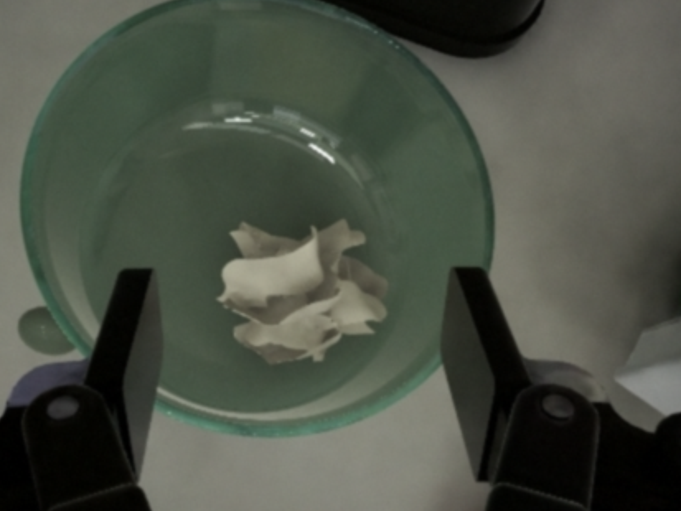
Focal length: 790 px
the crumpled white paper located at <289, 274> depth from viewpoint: 10 in.
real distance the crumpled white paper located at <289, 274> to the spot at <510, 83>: 7 in.
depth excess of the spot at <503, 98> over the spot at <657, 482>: 10 in.
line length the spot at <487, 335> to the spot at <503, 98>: 10 in.
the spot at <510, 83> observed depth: 14 in.
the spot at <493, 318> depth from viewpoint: 5 in.
